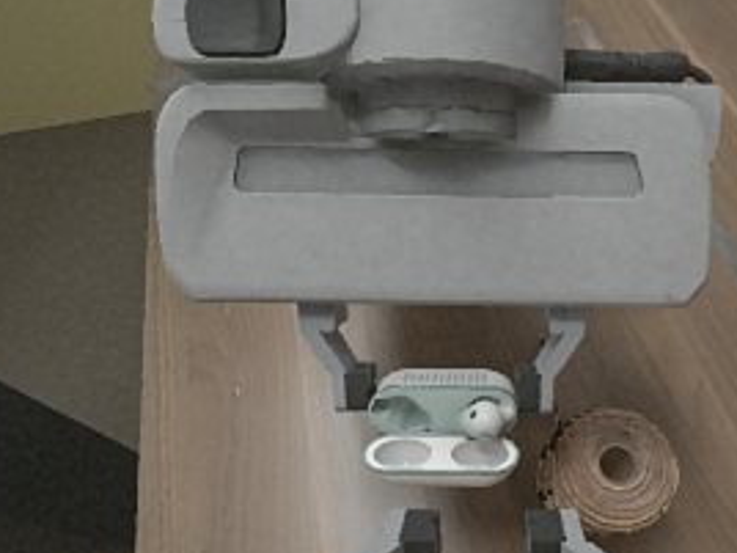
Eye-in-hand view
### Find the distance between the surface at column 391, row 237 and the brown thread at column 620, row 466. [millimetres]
182 millimetres.

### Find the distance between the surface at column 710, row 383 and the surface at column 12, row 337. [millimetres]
1748 millimetres.

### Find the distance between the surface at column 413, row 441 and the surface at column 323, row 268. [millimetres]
77 millimetres.

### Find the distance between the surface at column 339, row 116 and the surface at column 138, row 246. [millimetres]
1694 millimetres.

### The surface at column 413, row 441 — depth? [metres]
0.202 metres.

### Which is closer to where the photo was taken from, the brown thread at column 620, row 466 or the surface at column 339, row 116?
The surface at column 339, row 116.

